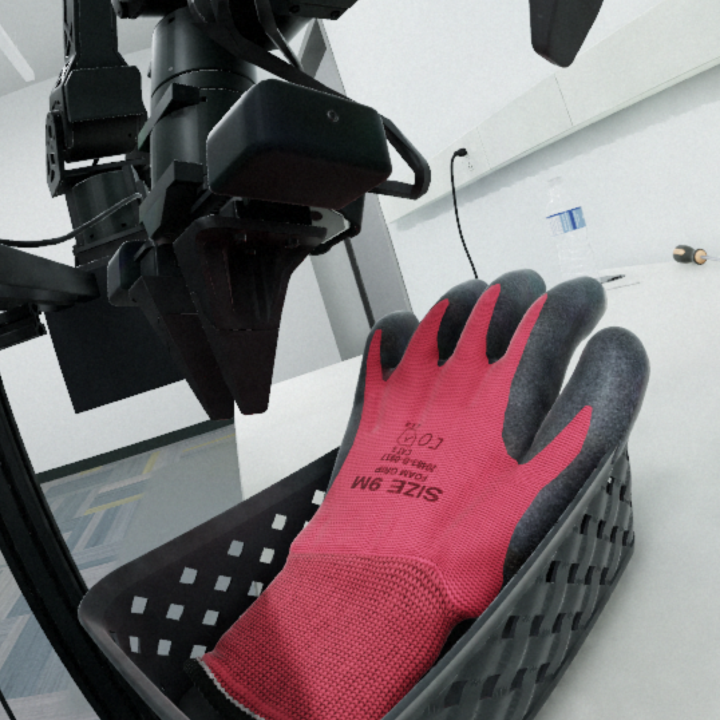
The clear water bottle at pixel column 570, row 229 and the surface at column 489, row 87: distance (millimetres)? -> ~611 millimetres
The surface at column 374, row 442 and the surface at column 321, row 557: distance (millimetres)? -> ~57 millimetres
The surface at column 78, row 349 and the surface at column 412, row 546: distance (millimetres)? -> ~321 millimetres
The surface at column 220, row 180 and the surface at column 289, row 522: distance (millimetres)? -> ~147 millimetres
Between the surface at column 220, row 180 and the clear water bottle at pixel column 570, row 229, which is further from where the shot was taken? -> The clear water bottle at pixel column 570, row 229
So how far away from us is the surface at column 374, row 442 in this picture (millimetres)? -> ~231 millimetres
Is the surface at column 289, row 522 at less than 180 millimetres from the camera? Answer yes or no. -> No
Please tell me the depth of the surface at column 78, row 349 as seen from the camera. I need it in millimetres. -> ~381 millimetres
